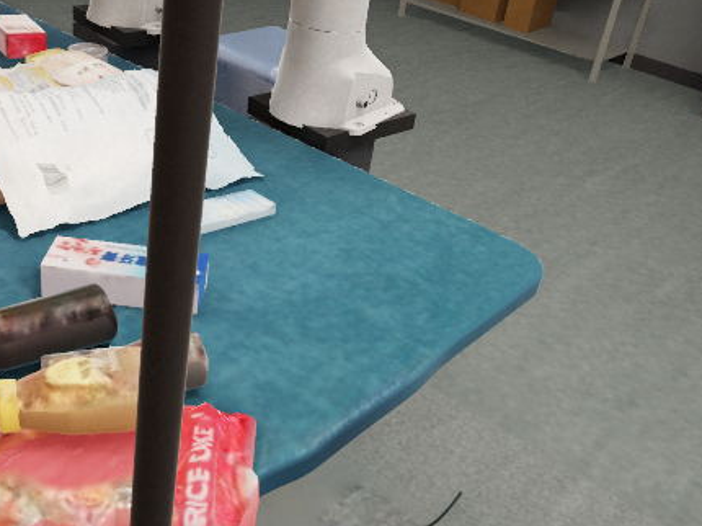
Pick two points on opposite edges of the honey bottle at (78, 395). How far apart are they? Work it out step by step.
True size ≈ 5.9 cm
Edges: (77, 357), (81, 434)
Apparent size = √((81 − 77)² + (434 − 357)²) = 77 px
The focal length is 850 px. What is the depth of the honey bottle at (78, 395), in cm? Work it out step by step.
Distance from the camera = focal length × true size ÷ apparent size = 850 × 5.9 ÷ 77 = 65.1 cm
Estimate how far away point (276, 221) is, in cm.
102.1
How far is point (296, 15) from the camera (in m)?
1.187
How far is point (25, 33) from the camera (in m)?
1.358
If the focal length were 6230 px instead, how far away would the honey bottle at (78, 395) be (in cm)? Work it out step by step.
Distance from the camera = focal length × true size ÷ apparent size = 6230 × 5.9 ÷ 77 = 477.4 cm
